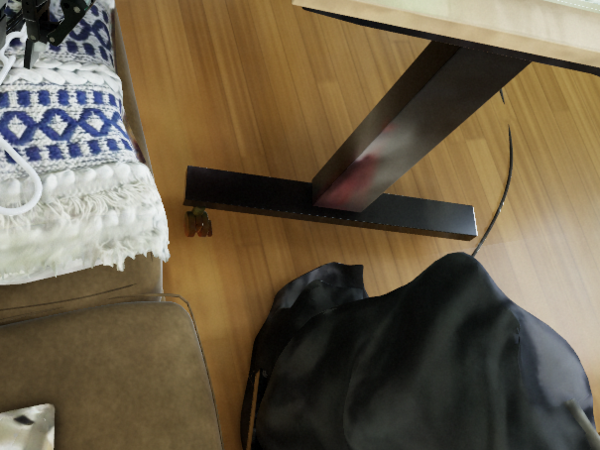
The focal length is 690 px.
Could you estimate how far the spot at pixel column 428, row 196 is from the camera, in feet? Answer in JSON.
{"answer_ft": 5.3}
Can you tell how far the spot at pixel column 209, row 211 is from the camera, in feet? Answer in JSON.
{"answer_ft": 4.7}
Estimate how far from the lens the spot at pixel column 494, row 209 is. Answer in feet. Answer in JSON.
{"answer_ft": 5.4}
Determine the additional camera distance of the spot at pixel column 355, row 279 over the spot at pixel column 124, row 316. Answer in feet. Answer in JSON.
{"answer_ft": 1.7}
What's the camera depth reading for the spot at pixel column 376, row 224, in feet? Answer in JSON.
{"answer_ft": 4.6}
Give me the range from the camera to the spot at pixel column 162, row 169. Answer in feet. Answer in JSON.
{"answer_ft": 4.7}
